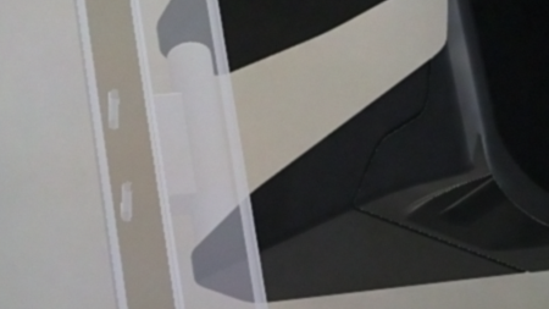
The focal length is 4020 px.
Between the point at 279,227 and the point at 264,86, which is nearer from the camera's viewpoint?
the point at 279,227

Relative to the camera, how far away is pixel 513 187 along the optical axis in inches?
15.84

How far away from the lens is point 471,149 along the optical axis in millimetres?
420

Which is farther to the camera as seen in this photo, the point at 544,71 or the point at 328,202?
the point at 328,202

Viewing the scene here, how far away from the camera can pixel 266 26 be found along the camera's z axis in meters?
0.485

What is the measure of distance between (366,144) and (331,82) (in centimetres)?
26.4

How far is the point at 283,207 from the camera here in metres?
0.454

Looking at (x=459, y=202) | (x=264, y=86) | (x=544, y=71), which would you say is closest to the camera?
(x=544, y=71)

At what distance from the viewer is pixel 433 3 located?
717 millimetres

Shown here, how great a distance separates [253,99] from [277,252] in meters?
0.246

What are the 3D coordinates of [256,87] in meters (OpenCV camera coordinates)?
(-0.003, -0.012, 0.704)

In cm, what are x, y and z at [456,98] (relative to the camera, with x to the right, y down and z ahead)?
(1.9, -0.6, 42.7)

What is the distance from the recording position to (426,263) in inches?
18.05

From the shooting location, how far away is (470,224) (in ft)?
1.469

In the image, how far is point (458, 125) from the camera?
1.400 ft

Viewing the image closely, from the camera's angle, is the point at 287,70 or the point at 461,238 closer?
the point at 461,238

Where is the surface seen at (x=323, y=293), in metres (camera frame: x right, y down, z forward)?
(0.006, 0.016, 0.471)

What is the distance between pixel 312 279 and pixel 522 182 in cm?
6.9

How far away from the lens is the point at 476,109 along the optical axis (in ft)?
1.337

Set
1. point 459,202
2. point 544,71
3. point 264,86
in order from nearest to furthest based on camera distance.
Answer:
point 544,71 → point 459,202 → point 264,86

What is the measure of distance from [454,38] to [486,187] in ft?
0.092
